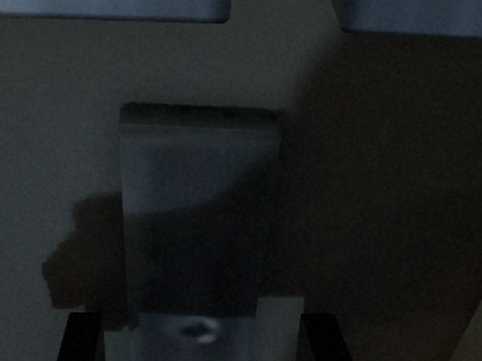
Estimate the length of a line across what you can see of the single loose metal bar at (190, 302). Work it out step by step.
True size ≈ 2.9 cm
Edges: (127, 302), (257, 302)
Size in pixels = 257 − 127 = 130 px
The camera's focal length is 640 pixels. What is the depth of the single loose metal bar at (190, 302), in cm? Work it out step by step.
Distance from the camera = focal length × true size / size in pixels = 640 × 2.9 / 130 = 14.3 cm
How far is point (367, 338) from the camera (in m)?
0.16
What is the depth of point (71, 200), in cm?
12.9
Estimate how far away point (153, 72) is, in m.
0.11
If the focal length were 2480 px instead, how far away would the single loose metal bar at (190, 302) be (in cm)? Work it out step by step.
Distance from the camera = focal length × true size / size in pixels = 2480 × 2.9 / 130 = 55.3 cm
